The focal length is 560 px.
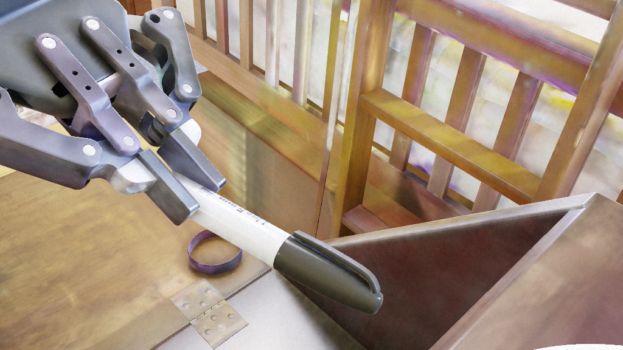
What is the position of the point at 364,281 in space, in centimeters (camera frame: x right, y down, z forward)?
(2.4, 4.9, 25.4)

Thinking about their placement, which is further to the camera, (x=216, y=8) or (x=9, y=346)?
(x=216, y=8)

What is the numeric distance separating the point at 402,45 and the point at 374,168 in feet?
0.895

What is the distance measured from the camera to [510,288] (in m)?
0.244

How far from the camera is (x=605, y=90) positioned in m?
0.670

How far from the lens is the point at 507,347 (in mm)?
221

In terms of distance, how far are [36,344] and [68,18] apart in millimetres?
337

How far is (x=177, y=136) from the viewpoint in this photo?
279 mm

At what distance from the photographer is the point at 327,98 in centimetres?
120.5

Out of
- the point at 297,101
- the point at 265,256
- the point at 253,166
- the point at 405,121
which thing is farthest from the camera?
the point at 253,166

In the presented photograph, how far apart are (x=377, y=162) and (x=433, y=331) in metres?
0.752

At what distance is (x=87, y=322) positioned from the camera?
0.511 metres

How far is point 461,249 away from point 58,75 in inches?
10.20

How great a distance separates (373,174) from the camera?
3.886ft

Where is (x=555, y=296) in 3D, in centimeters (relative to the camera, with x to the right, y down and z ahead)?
(10.6, 5.3, 24.2)

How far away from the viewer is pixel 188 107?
0.965 feet

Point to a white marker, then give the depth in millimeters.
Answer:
(259, 235), 265 millimeters

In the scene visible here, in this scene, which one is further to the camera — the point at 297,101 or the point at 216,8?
the point at 216,8
